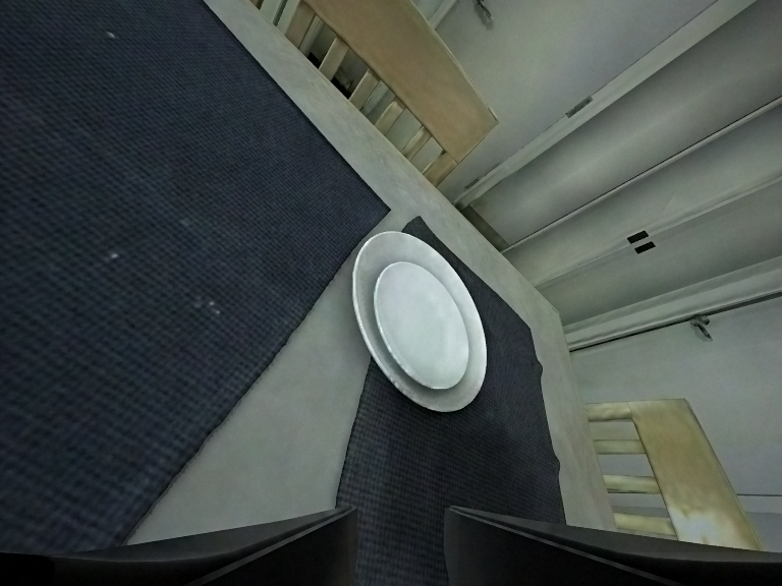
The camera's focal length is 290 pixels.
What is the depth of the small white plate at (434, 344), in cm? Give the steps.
True size: about 13.7 cm
Edge pixels: (390, 264), (451, 386)
Size in the image = sqrt((451 - 390)^2 + (386 - 264)^2) = 136 px
Distance from the camera = focal length * true size / size in the image = 290 * 13.7 / 136 = 29.2 cm
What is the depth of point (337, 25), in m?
0.429
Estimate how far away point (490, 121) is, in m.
0.519
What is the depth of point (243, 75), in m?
0.301
